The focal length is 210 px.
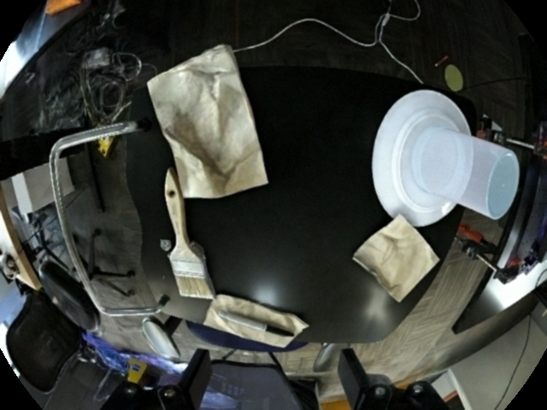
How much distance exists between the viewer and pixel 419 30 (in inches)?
25.78

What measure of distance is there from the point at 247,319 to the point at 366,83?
38.3 centimetres

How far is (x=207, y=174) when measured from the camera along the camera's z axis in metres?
0.217

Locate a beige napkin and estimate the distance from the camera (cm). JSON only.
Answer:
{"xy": [197, 97], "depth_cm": 20.4}

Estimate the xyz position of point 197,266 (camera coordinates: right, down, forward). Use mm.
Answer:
(-104, 85, 272)

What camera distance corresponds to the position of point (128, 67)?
0.721 m

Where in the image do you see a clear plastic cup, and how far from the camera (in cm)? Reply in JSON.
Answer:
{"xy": [465, 159], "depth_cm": 13.6}

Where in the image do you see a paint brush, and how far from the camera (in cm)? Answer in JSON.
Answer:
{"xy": [185, 257], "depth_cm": 26.7}

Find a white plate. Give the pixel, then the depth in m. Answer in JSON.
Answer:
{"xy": [407, 194], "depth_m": 0.232}

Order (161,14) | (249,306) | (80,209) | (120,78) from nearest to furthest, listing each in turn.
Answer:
1. (249,306)
2. (161,14)
3. (120,78)
4. (80,209)

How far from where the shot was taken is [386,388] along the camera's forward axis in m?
0.061

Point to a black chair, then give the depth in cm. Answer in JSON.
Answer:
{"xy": [64, 318], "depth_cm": 79.5}

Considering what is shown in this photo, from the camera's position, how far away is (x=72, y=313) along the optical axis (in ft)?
2.437

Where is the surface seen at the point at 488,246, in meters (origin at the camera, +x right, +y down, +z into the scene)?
(0.426, 0.082, 0.261)

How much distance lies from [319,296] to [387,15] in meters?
1.211

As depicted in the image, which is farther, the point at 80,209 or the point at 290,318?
the point at 80,209

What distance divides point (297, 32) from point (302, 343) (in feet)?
4.354

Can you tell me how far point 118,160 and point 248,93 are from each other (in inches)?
43.52

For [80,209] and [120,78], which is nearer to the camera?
[120,78]

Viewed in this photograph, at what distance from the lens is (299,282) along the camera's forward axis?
0.297 m

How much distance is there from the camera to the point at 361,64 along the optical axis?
2.514 feet

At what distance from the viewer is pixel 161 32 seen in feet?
2.275
